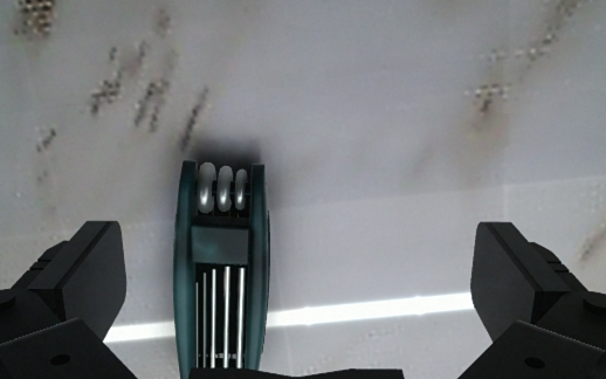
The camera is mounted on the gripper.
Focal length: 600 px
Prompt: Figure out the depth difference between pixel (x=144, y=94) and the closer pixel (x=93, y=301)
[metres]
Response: 0.129

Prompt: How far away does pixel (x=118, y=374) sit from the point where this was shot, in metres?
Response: 0.075

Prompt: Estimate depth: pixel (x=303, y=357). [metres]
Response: 0.298

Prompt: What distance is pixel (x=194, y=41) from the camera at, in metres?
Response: 0.248

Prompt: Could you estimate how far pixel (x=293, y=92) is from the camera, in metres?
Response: 0.255

